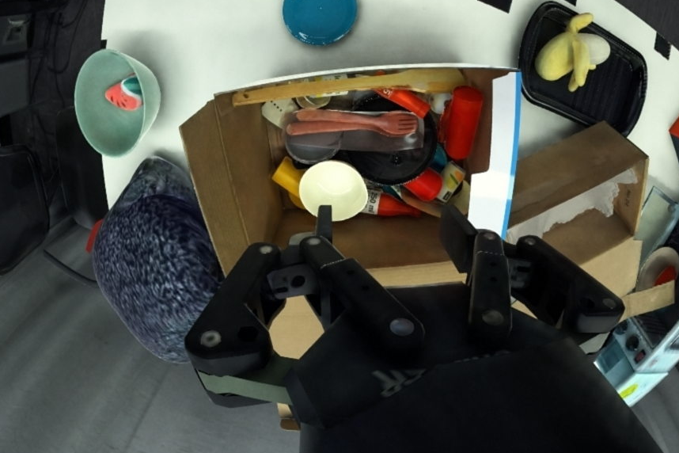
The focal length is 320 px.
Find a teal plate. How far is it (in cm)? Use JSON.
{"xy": [312, 2], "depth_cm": 37.0}
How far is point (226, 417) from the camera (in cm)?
70.7
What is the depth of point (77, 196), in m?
0.926
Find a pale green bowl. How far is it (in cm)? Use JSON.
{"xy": [130, 127], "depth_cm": 44.7}
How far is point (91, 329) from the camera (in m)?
0.799
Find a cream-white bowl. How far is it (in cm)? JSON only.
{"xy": [339, 188], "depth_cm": 41.9}
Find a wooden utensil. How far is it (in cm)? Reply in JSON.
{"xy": [429, 82], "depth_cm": 36.1}
